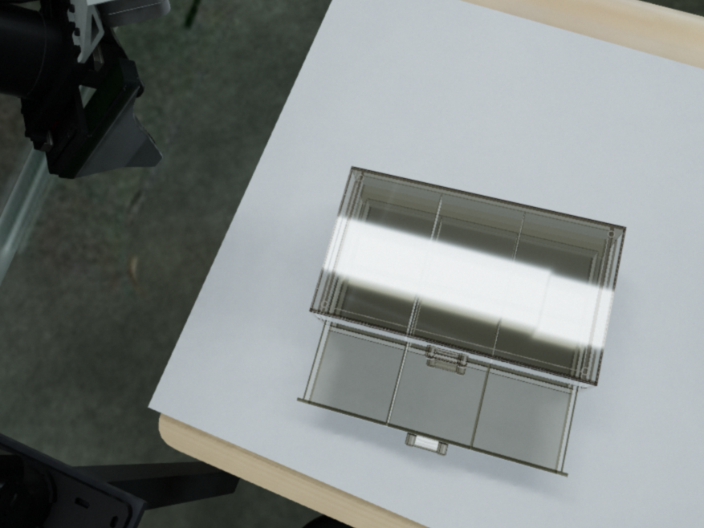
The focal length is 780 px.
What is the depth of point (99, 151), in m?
0.53
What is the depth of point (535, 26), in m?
0.82
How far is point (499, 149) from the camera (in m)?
0.78
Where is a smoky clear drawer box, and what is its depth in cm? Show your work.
Pixel: (438, 362)
Endpoints: (314, 292), (602, 356)
Size in the image = sqrt((602 - 314)^2 + (356 - 292)^2) = 295 px
Real size ≈ 23.7 cm
Distance = focal length * real size / size in the image = 780 * 23.7 / 295 = 62.7 cm
